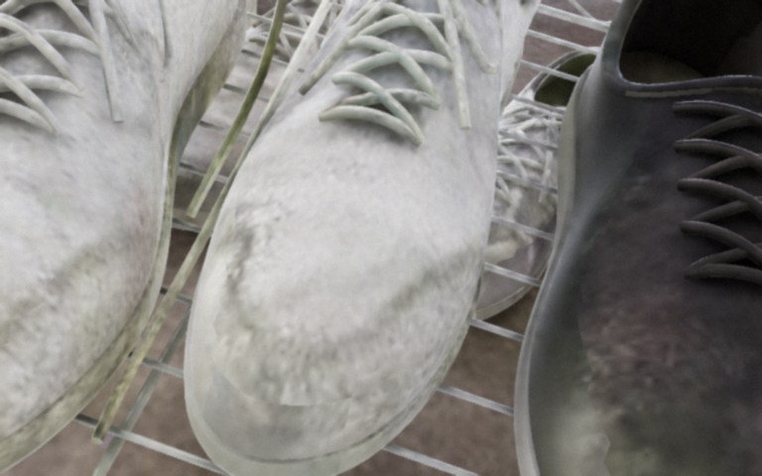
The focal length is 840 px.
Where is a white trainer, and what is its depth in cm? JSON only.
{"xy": [320, 307], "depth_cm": 24.6}
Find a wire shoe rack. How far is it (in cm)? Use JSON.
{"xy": [149, 389], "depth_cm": 28.6}
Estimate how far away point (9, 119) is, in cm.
25.7
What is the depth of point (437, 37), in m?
0.292
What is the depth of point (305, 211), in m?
0.263
